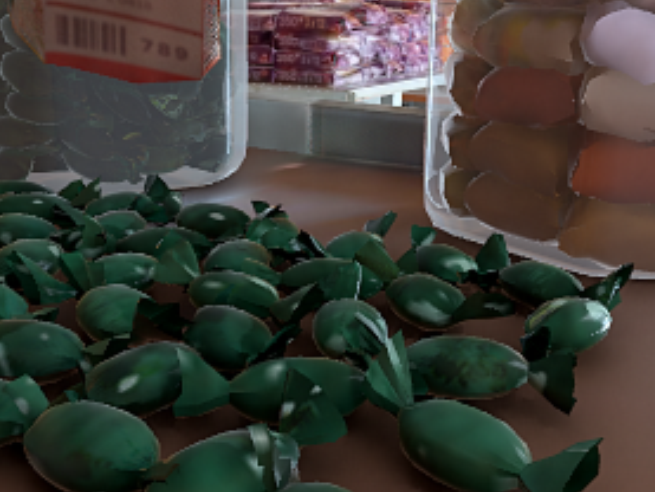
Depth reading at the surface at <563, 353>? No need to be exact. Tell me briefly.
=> 17 centimetres, roughly.
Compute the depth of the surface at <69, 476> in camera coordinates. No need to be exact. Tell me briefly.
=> 14 centimetres.
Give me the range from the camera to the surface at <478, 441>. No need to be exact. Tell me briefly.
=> About 14 centimetres.
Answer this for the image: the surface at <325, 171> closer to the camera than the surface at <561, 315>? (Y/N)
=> N
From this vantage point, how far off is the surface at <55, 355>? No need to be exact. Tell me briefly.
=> Somewhere near 18 centimetres.
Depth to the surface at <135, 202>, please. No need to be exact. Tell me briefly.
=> It's roughly 29 centimetres from the lens.
